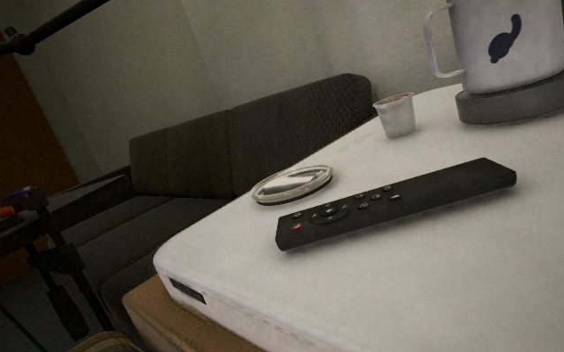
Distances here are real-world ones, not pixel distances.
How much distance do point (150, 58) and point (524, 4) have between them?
1828 mm

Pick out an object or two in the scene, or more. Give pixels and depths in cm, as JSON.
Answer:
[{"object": "white mug", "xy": [486, 31], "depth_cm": 30.9}, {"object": "black remote control", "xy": [418, 196], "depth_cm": 21.2}, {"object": "small container", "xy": [391, 110], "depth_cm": 40.2}]

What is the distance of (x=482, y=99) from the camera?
12.96 inches

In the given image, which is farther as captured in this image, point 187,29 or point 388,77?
point 187,29

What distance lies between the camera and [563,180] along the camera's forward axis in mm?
201

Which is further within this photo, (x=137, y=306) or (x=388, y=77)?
(x=388, y=77)

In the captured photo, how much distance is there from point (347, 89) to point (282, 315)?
75.6 cm

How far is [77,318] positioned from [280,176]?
0.391m

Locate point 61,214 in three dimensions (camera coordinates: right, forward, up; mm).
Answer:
(-302, 472, -53)

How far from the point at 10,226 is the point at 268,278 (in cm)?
41.5

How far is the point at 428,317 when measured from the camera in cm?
13.9

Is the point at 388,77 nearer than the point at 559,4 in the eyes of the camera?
No

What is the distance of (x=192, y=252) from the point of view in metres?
0.290

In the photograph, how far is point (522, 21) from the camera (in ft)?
0.964

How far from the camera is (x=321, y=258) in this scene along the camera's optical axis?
0.688 feet

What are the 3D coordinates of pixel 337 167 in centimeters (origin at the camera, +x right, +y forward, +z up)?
(6.1, 38.1, 0.9)

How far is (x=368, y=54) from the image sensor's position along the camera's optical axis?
943 millimetres

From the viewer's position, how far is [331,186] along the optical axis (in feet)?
1.077
